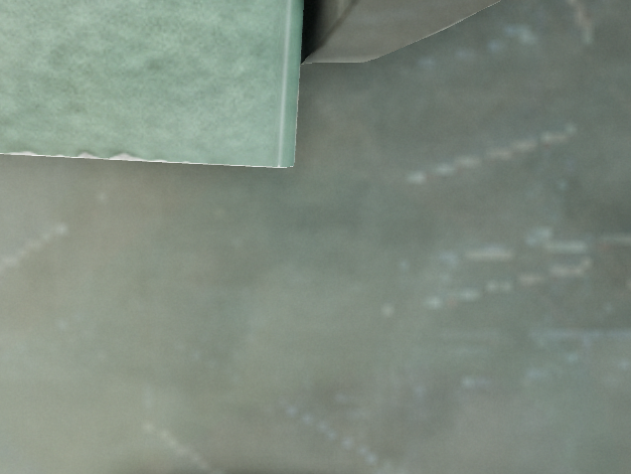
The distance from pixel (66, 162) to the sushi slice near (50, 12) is 44 millimeters.
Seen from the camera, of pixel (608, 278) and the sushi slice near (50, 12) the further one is pixel (608, 278).
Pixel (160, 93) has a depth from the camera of 78 millimeters.
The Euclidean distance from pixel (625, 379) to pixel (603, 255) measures 23 millimeters.
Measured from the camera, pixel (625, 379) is 133 millimeters away.
